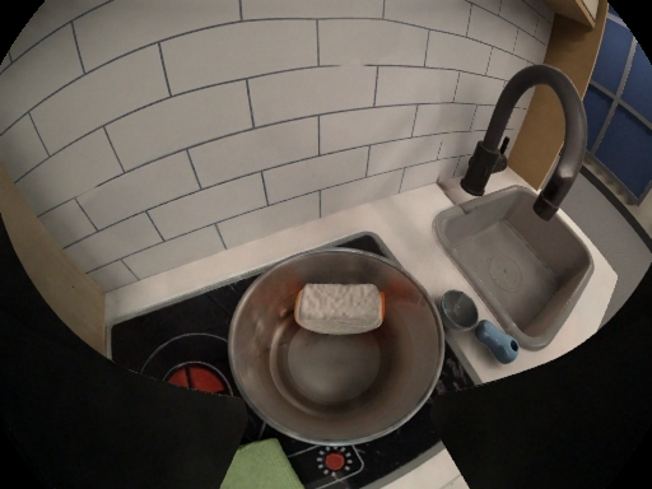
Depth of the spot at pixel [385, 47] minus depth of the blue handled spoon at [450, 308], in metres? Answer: -0.043
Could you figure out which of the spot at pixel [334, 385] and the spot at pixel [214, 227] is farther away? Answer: spot at pixel [214, 227]
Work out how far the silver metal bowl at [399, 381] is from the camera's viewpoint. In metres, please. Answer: 0.148
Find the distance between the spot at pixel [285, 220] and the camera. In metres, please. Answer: 0.245
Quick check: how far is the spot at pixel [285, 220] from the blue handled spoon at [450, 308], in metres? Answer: 0.170
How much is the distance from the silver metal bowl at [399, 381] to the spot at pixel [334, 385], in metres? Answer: 0.044
